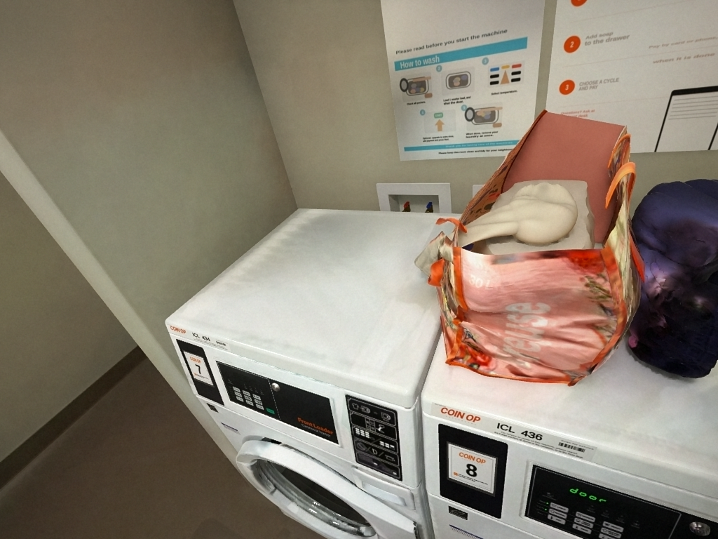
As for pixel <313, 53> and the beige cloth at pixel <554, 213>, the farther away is pixel <313, 53>.
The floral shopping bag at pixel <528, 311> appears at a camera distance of 467 mm.
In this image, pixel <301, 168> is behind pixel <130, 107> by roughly 522 mm.
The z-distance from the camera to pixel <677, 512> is 449 mm.
